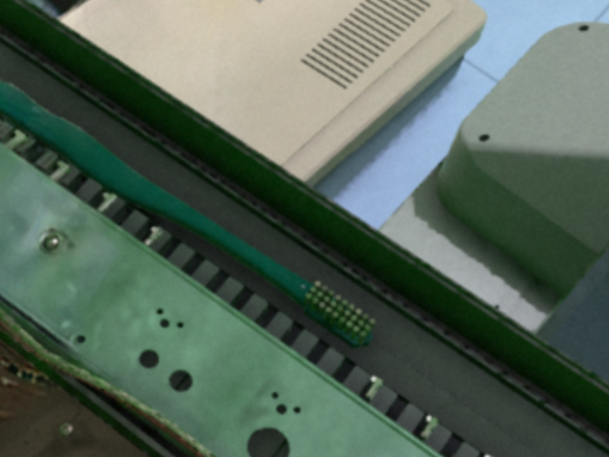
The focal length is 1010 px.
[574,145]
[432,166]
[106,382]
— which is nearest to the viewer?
[106,382]

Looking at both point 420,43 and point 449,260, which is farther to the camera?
point 420,43

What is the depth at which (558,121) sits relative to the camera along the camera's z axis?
97.1 cm

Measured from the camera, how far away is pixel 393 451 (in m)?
0.341

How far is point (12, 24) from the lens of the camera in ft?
1.389

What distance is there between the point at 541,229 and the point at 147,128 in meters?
0.657

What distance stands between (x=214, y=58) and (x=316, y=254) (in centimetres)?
91.0

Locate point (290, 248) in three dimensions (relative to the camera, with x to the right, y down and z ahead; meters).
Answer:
(-0.005, 0.008, 0.391)

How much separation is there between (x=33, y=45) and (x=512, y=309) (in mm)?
724

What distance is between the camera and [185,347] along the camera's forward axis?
0.350 metres

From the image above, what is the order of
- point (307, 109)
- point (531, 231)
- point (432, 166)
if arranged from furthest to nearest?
1. point (432, 166)
2. point (307, 109)
3. point (531, 231)

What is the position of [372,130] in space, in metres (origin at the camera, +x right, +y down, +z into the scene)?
(0.085, -0.123, 1.275)

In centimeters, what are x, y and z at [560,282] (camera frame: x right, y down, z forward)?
(25.9, 5.5, 104.4)

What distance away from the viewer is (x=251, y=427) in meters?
0.339

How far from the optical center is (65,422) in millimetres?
342

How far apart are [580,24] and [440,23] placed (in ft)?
0.925

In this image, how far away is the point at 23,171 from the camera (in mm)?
374

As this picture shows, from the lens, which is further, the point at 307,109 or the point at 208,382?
the point at 307,109

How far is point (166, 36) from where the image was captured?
4.172 ft

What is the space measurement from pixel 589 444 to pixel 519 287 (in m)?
0.702

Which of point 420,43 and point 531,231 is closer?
point 531,231

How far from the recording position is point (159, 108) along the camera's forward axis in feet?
1.314

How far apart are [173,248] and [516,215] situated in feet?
2.224
